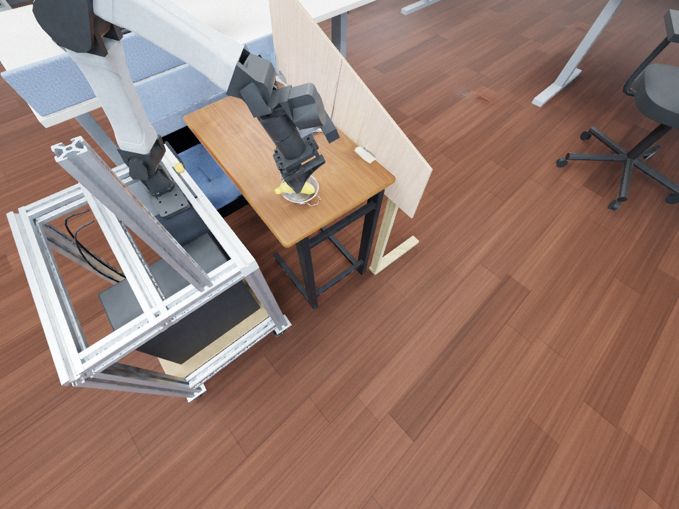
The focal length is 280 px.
which of the surface at (x=125, y=240) and the surface at (x=331, y=440) does the camera see from farther away
surface at (x=331, y=440)
The surface at (x=32, y=252) is how far from the camera? I need it in millimeters. Digits only.
649
whats closer to the camera the surface at (x=189, y=445) or the surface at (x=545, y=200)
surface at (x=189, y=445)
depth of the surface at (x=595, y=310)
I need it in millimeters. Digits only.
1252
please estimate depth for the surface at (x=363, y=323)
I need it in millimeters. Digits only.
1200
distance the surface at (x=189, y=445) and the surface at (x=545, y=200)
I need it in millimeters. Digits only.
2034
